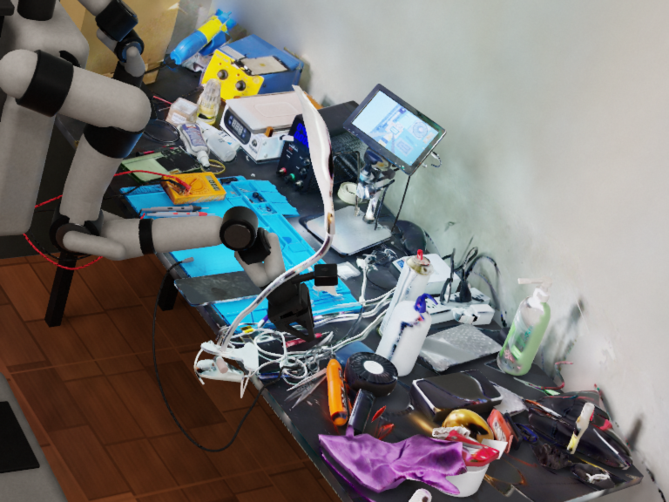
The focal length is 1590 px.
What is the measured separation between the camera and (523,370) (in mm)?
3007

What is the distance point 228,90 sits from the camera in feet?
11.560

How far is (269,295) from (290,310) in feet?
0.156

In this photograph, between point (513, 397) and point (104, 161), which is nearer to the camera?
point (104, 161)

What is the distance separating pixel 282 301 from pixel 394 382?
244mm

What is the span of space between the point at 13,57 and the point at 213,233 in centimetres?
46.7

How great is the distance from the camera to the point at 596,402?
116.47 inches

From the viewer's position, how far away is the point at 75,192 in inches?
106.62

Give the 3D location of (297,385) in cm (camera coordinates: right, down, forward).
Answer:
(-6.4, 23.4, 276.6)

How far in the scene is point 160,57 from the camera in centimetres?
349.1

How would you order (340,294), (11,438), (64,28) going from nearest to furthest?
(64,28) < (340,294) < (11,438)

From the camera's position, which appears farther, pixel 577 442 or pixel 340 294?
pixel 340 294

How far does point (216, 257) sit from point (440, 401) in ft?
1.738

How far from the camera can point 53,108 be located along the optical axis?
256.7 centimetres

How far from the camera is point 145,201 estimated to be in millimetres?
3127

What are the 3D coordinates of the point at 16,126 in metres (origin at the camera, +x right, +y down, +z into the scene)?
(-0.536, -0.210, 2.691)

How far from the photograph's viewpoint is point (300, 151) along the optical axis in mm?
3300
